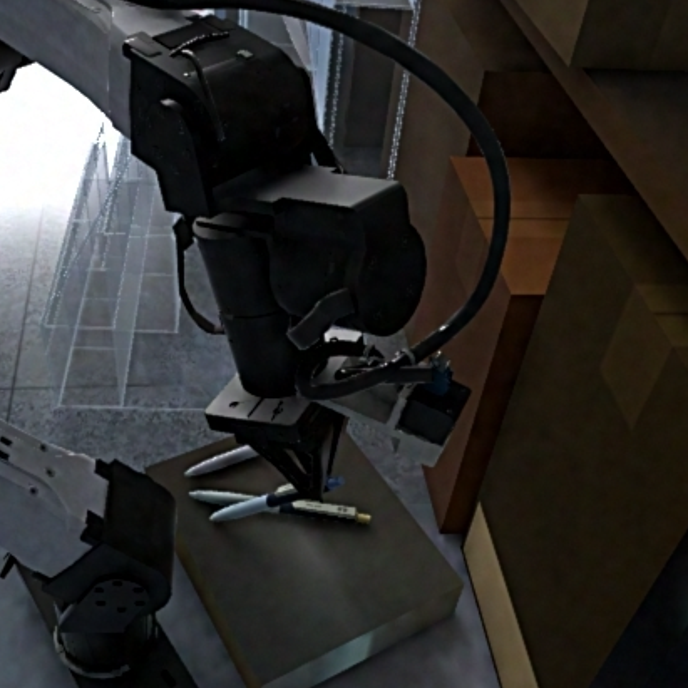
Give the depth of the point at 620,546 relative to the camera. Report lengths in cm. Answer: Around 44.5cm.
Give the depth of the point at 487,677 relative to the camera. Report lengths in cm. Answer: Around 62.0cm.
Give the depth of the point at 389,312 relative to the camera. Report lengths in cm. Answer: Around 43.2cm.
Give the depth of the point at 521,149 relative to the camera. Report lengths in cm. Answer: Around 73.8cm.
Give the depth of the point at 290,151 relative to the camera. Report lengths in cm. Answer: Around 48.3cm.
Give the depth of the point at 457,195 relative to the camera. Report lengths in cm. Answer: Around 68.7cm.
